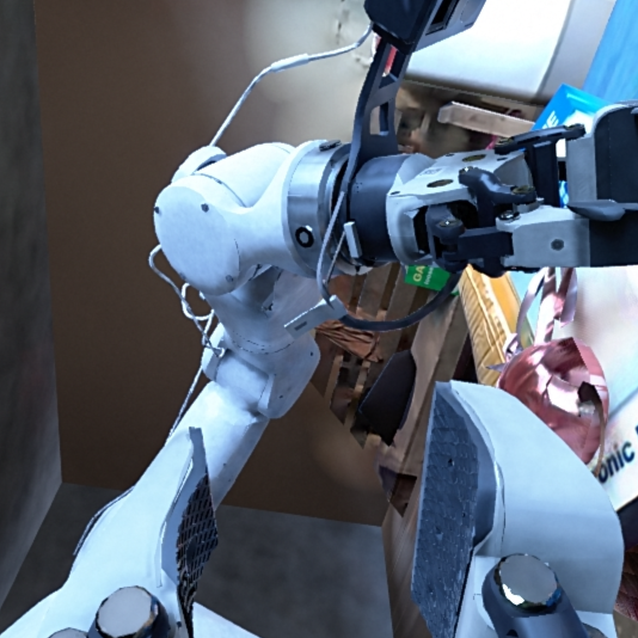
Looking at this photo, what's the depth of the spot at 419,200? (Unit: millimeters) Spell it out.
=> Two hundred eighty-eight millimetres
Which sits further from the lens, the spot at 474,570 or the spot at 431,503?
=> The spot at 431,503
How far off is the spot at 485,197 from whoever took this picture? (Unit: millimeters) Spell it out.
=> Two hundred sixty-six millimetres
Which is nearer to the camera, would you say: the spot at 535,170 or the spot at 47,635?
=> The spot at 47,635
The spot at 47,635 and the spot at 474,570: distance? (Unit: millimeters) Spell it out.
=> Sixty-two millimetres
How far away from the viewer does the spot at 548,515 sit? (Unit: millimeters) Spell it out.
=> Eighty-two millimetres
